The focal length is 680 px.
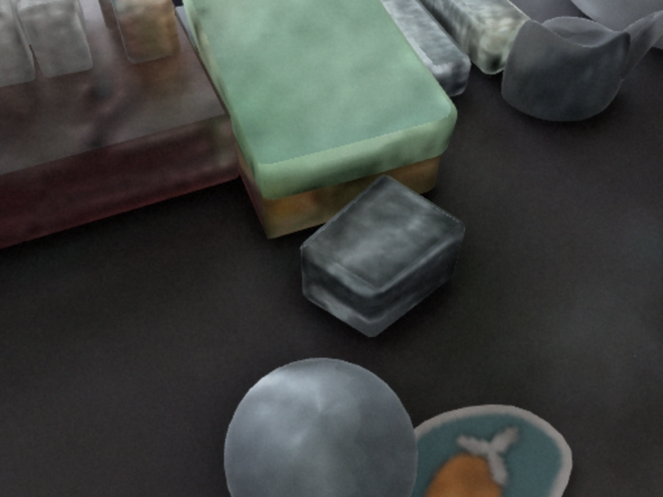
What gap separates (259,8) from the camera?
0.314 m

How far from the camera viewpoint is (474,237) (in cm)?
28.6

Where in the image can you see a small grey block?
[358, 249]

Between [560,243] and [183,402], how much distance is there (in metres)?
0.165

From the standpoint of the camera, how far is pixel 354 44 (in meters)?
0.298

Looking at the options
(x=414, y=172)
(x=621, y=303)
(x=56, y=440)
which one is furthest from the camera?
(x=414, y=172)

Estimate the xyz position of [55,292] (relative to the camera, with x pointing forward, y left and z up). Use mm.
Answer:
(268, 109, -17)

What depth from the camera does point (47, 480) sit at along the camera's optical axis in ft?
0.724

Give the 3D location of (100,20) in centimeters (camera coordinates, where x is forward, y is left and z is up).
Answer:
(31.6, 10.7, 10.5)

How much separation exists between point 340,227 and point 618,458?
12.3cm

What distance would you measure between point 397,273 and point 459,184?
0.088 meters

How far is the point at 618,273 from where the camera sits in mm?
275

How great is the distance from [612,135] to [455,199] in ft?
0.293

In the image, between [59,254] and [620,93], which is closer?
[59,254]

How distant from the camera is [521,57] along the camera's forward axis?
31.8 centimetres

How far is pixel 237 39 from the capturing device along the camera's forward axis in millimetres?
300

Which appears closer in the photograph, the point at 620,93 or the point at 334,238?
the point at 334,238

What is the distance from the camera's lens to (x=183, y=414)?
236mm

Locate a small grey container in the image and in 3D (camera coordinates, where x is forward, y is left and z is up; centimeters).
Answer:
(577, 61), at (30.7, -11.0, 8.3)
